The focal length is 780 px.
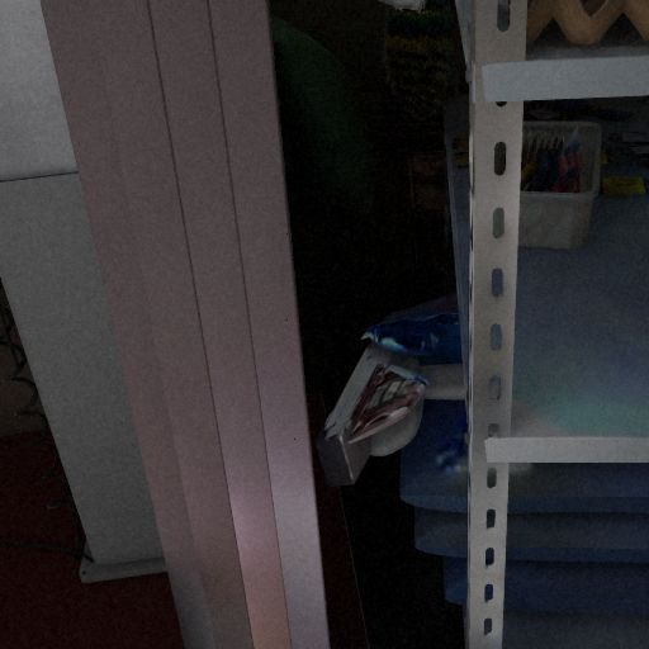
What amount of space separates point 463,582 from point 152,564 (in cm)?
42.4

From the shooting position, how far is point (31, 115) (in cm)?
78.9

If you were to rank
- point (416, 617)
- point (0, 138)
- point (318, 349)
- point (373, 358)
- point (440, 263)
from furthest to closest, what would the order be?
point (440, 263) > point (318, 349) > point (416, 617) > point (373, 358) > point (0, 138)

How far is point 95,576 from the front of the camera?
42.30 inches

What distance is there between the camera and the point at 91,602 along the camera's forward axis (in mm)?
1048

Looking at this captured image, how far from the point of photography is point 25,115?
2.587 feet

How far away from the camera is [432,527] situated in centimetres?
93.8

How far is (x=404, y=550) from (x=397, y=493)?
0.512ft

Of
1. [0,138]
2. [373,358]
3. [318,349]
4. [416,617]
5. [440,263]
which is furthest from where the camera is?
[440,263]

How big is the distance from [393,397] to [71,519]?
598mm

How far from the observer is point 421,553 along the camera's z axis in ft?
4.812

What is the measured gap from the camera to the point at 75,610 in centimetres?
104.0

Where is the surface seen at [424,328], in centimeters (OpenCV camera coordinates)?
(12.2, 0.5, 96.1)

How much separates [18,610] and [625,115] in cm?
131.7

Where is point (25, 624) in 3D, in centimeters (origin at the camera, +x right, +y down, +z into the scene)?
(-39.2, 39.4, 102.7)

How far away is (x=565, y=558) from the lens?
3.060 feet

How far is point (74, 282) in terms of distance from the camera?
0.874 m

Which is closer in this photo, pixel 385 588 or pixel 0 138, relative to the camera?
pixel 0 138

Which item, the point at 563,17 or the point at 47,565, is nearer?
the point at 563,17

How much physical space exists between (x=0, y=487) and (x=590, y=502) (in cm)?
91.5

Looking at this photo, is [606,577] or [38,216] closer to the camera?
[38,216]

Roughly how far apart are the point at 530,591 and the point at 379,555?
537 mm

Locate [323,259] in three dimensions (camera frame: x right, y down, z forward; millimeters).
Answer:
(-2, -218, 2609)
